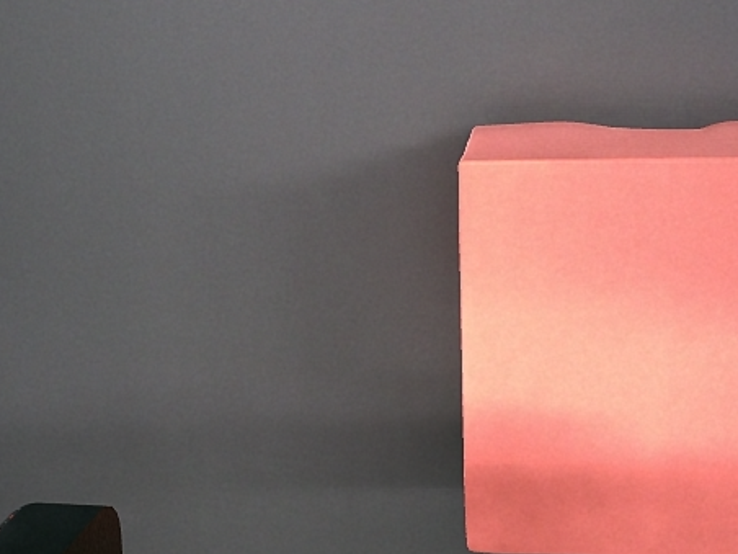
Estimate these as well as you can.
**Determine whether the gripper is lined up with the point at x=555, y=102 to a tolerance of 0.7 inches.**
no

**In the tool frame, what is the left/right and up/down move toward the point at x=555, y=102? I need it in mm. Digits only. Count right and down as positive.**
(-1, -34)

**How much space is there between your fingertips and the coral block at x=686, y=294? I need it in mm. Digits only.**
55

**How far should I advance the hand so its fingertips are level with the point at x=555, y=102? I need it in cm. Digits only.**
10.8

